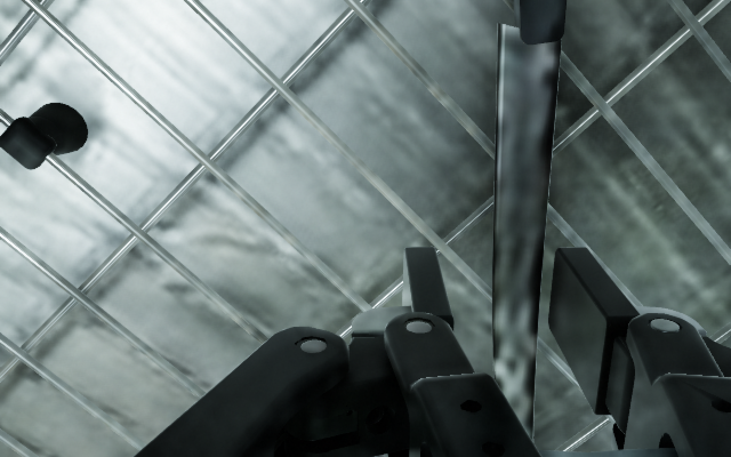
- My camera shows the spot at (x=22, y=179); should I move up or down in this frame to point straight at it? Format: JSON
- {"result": "up"}
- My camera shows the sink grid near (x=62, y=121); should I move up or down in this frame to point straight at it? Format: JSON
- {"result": "up"}
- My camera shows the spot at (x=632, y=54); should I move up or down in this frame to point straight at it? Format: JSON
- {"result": "up"}
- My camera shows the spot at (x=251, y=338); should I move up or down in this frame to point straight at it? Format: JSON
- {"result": "down"}
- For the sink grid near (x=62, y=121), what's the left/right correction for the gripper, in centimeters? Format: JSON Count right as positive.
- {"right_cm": -11.0}
